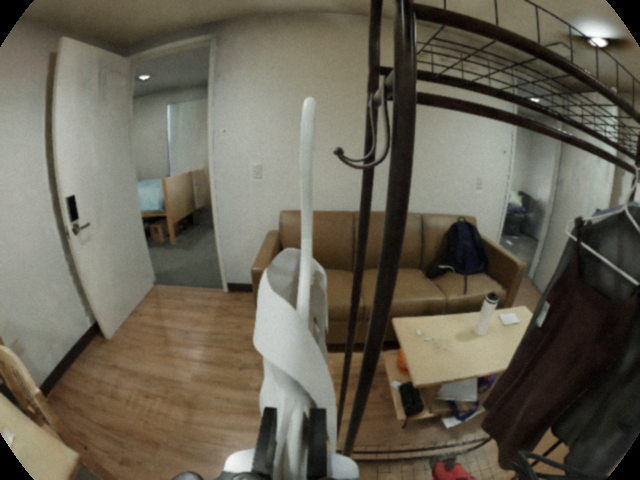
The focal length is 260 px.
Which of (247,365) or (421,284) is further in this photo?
(421,284)

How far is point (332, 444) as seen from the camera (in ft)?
0.368

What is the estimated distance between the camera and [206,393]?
130.0 centimetres

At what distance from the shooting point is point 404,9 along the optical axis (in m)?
0.140

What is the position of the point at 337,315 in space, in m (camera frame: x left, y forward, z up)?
(-0.110, 1.563, -0.472)

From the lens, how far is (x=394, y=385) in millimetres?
1259

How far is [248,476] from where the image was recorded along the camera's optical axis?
0.197 feet

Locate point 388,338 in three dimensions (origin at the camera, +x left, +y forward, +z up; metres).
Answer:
(-0.479, 1.668, -0.689)

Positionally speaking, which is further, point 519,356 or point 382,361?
point 382,361

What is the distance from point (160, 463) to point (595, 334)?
178.5cm

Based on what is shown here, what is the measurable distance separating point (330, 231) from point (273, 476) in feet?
6.321

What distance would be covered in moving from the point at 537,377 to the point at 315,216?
5.819 feet

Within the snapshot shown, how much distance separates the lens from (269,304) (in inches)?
5.00

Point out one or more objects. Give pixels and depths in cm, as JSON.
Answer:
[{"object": "backpack", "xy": [438, 265], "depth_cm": 184.3}, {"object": "white water bottle", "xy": [488, 314], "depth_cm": 113.5}, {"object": "clothes rack", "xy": [404, 131], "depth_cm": 17.8}, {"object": "maroon garment", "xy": [559, 352], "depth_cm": 42.1}, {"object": "black pouch", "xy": [411, 394], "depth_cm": 113.9}]

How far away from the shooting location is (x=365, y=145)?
0.389 metres

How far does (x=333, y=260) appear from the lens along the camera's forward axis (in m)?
2.014

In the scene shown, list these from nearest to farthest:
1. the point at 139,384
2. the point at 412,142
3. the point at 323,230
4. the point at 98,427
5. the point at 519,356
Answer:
the point at 412,142 → the point at 519,356 → the point at 98,427 → the point at 139,384 → the point at 323,230

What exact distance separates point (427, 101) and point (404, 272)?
1.819m
